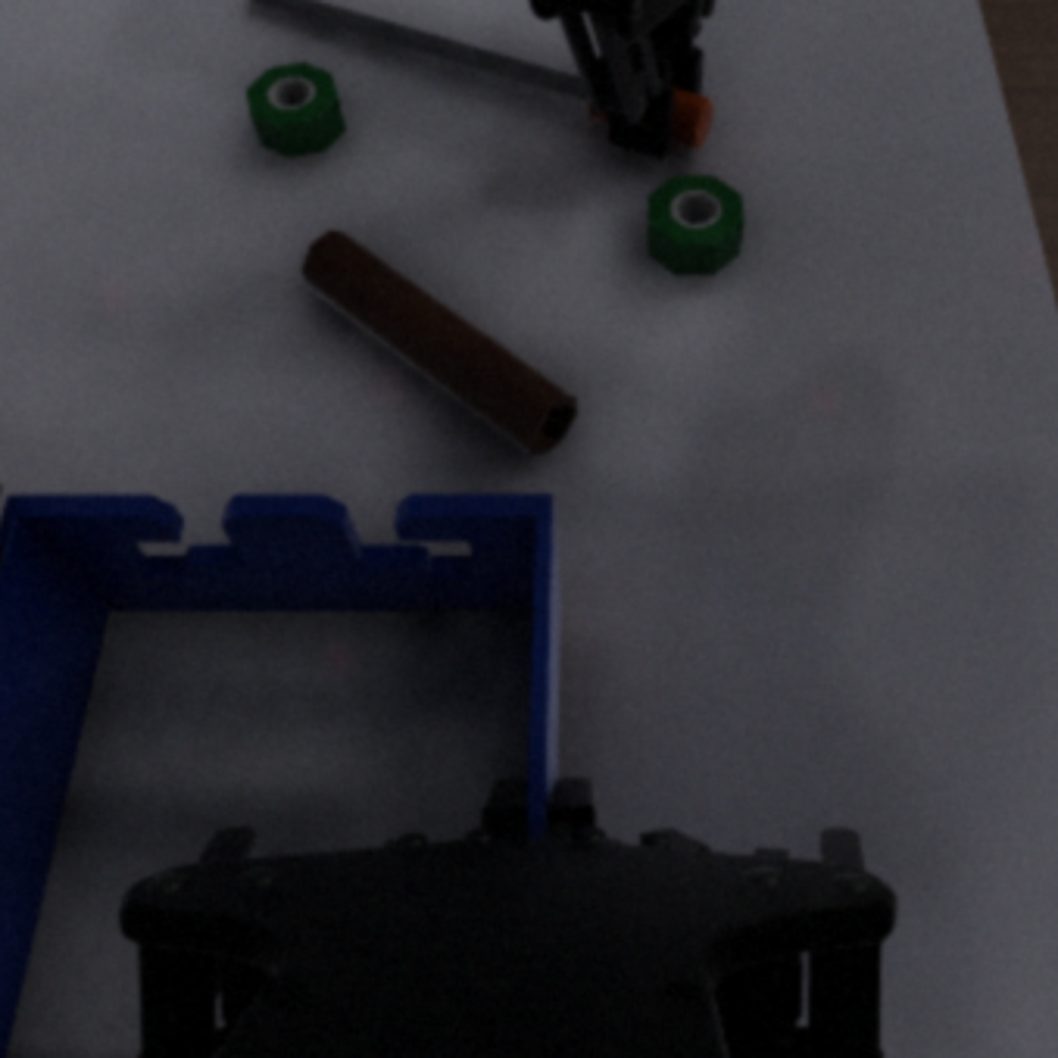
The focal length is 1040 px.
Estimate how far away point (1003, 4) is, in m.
1.48
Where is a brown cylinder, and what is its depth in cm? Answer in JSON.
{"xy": [535, 404], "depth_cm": 25.1}
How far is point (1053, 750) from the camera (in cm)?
22.9
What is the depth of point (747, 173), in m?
0.31
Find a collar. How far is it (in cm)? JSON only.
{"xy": [694, 238], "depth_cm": 28.1}
